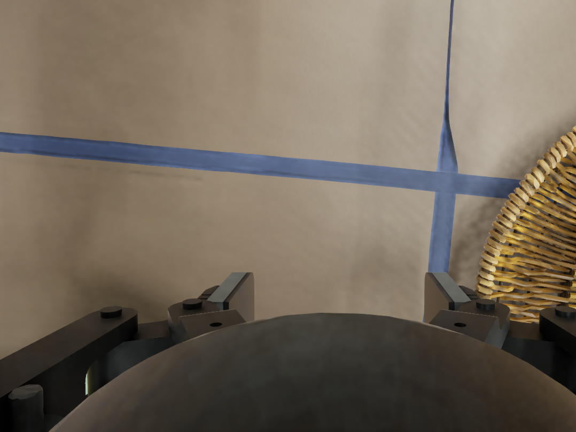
**Guess how far the spot at pixel (184,121) is from the lens. I need it in mm. Digits only.**
255

**how far forward must the claw go to be level with the spot at pixel (49,122)
I need it in mm. Digits only.**
87

**how far sideways is the spot at pixel (49,122) from the tool tip
I need it in mm.**
left by 147

**In the wrist view, how should the gripper be shifted to sit in line with the spot at pixel (184,121) (mm)?**
left by 79, then up by 66

